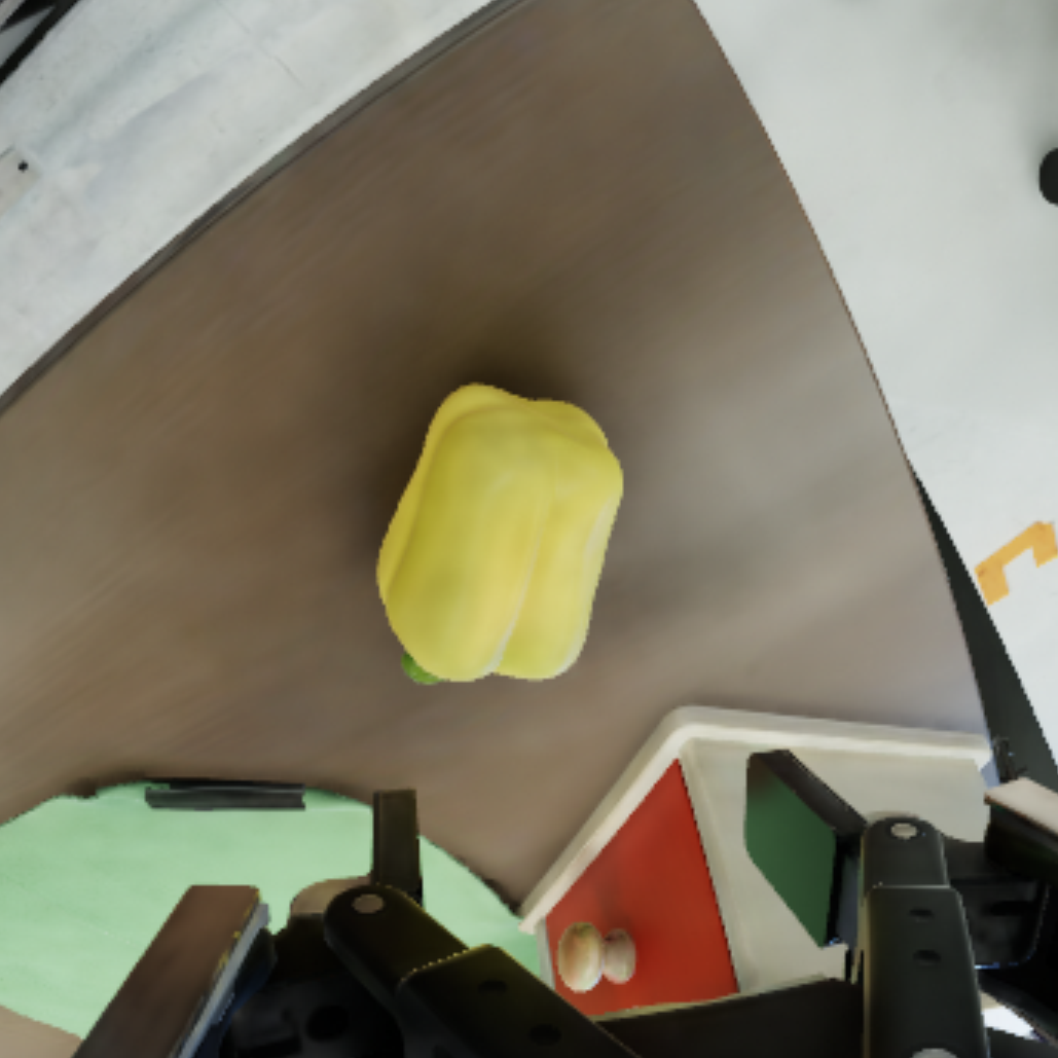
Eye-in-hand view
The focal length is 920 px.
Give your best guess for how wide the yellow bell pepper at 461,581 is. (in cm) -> 4 centimetres.
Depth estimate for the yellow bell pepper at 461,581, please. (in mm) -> 180 millimetres.
